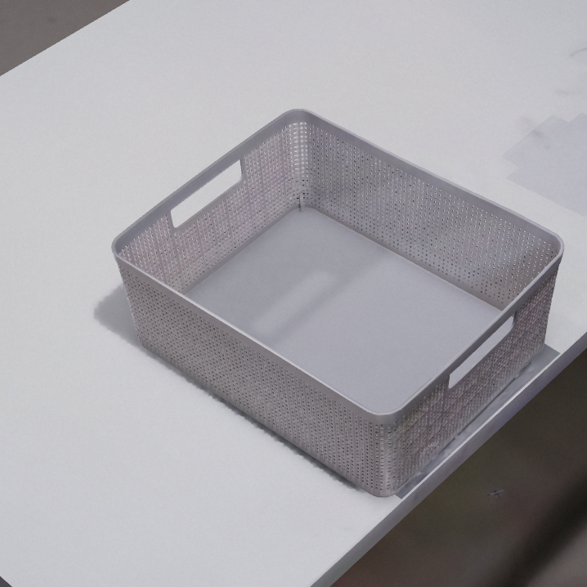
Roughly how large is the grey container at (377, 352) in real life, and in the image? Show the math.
True size ≈ 36.2 cm
Edges: (184, 183), (502, 389)
Size in pixels = √((502 - 184)² + (389 - 183)²) = 379 px
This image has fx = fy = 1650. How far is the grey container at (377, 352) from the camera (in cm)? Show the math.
Distance from the camera = focal length × true size / size in pixels = 1650 × 36.2 / 379 = 157.6 cm
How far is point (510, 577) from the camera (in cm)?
228.2
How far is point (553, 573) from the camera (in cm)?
228.3
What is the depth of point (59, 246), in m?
1.727
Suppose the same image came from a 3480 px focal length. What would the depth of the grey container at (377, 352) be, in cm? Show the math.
Distance from the camera = focal length × true size / size in pixels = 3480 × 36.2 / 379 = 332.4 cm
